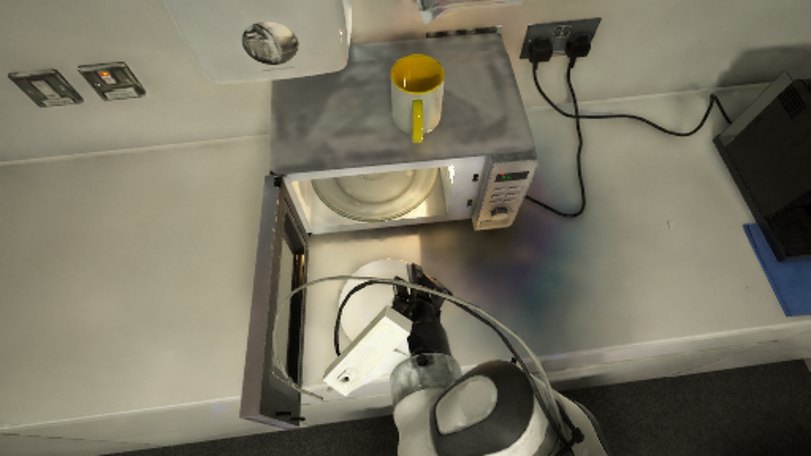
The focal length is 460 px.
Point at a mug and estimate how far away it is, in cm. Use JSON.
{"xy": [425, 108], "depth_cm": 70.5}
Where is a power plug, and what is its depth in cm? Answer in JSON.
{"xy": [540, 49], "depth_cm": 91.4}
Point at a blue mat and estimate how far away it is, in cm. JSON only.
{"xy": [783, 282], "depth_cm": 90.7}
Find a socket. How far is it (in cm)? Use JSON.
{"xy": [559, 45], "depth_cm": 94.0}
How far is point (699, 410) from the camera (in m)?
1.64
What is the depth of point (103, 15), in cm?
76.0
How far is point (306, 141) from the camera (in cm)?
75.3
